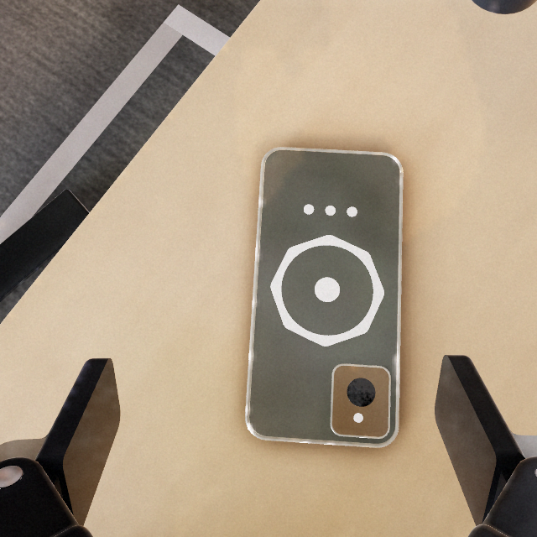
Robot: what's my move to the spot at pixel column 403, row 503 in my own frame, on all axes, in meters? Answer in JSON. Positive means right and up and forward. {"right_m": 0.063, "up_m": -0.126, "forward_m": 0.059}
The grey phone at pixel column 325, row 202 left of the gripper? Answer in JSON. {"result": false}
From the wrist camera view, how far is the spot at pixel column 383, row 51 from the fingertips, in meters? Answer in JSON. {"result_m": 0.220}
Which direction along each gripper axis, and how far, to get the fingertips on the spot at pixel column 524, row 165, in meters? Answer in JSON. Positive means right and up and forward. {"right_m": 0.136, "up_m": 0.013, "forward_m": 0.159}
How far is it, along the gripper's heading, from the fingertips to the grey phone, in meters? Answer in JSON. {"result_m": 0.137}
